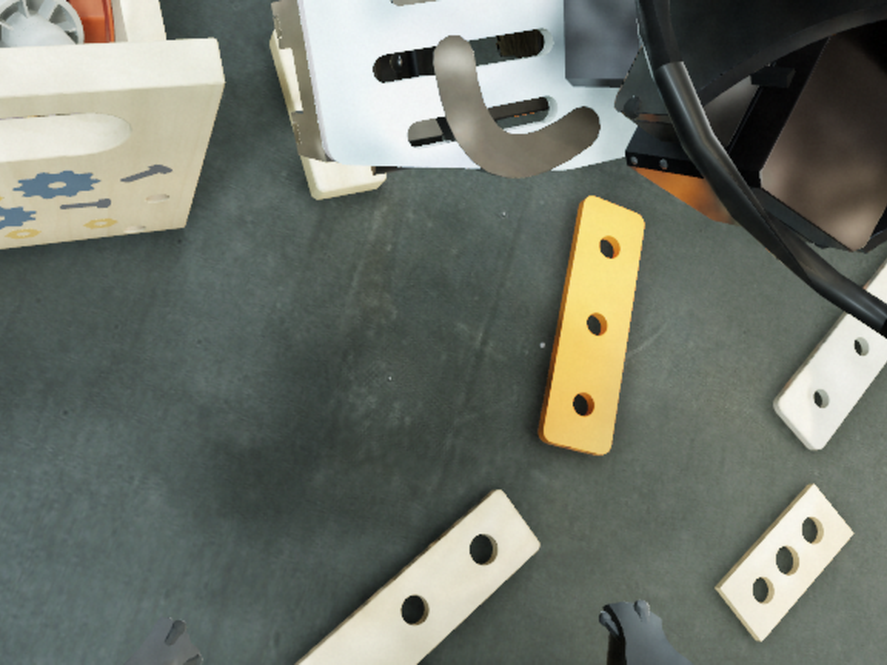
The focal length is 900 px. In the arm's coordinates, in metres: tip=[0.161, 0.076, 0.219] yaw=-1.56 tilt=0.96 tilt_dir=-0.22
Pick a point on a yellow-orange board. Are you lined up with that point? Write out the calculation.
Yellow-orange board: at (604, 354)
Going straight down, the gripper lands at: (205, 553)
Offset right in the image ≈ 0.162 m
Offset up in the image ≈ 0.079 m
Image right, in the arm's axes = (cos(yaw), sin(yaw)) = (cos(-1.56), sin(-1.56)) = (0.011, -1.000)
Image up, in the arm's axes = (-sin(yaw), cos(yaw)) = (1.000, 0.011)
Move = offset right · image right + offset up · image up = 0.162 · (0.011, -1.000) + 0.079 · (1.000, 0.011) = (0.081, -0.161) m
New position = tip + move = (0.161, 0.076) + (0.081, -0.161) = (0.242, -0.085) m
Length of the move = √(0.081² + (-0.161)²) = 0.180 m
Lined up (within 0.02 m)? 0.180 ≥ 0.02, so no
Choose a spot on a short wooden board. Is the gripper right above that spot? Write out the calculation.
Short wooden board: at (741, 599)
Going straight down, the gripper lands at: (205, 553)
Offset right in the image ≈ 0.224 m
Offset up in the image ≈ -0.022 m
Image right, in the arm's axes = (cos(yaw), sin(yaw)) = (cos(-1.56), sin(-1.56)) = (0.011, -1.000)
Image up, in the arm's axes = (-sin(yaw), cos(yaw)) = (1.000, 0.011)
Move = offset right · image right + offset up · image up = 0.224 · (0.011, -1.000) + (-0.022) · (1.000, 0.011) = (-0.020, -0.224) m
New position = tip + move = (0.161, 0.076) + (-0.020, -0.224) = (0.141, -0.148) m
Length of the move = √((-0.020)² + (-0.224)²) = 0.225 m
Lined up (within 0.02 m)? 0.225 ≥ 0.02, so no
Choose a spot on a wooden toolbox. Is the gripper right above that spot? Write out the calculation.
Wooden toolbox: at (30, 170)
Going straight down, the gripper lands at: (205, 553)
Offset right in the image ≈ -0.062 m
Offset up in the image ≈ 0.109 m
Image right, in the arm's axes = (cos(yaw), sin(yaw)) = (cos(-1.56), sin(-1.56)) = (0.011, -1.000)
Image up, in the arm's axes = (-sin(yaw), cos(yaw)) = (1.000, 0.011)
Move = offset right · image right + offset up · image up = -0.062 · (0.011, -1.000) + 0.109 · (1.000, 0.011) = (0.108, 0.063) m
New position = tip + move = (0.161, 0.076) + (0.108, 0.063) = (0.269, 0.139) m
Length of the move = √(0.108² + 0.063²) = 0.125 m
Lined up (within 0.02 m)? 0.125 ≥ 0.02, so no
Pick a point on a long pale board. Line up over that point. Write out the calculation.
Long pale board: at (836, 362)
Going straight down, the gripper lands at: (205, 553)
Offset right in the image ≈ 0.286 m
Offset up in the image ≈ 0.083 m
Image right, in the arm's axes = (cos(yaw), sin(yaw)) = (cos(-1.56), sin(-1.56)) = (0.011, -1.000)
Image up, in the arm's axes = (-sin(yaw), cos(yaw)) = (1.000, 0.011)
Move = offset right · image right + offset up · image up = 0.286 · (0.011, -1.000) + 0.083 · (1.000, 0.011) = (0.086, -0.285) m
New position = tip + move = (0.161, 0.076) + (0.086, -0.285) = (0.247, -0.209) m
Length of the move = √(0.086² + (-0.285)²) = 0.298 m
Lined up to begin with (within 0.02 m)? 0.298 ≥ 0.02, so no
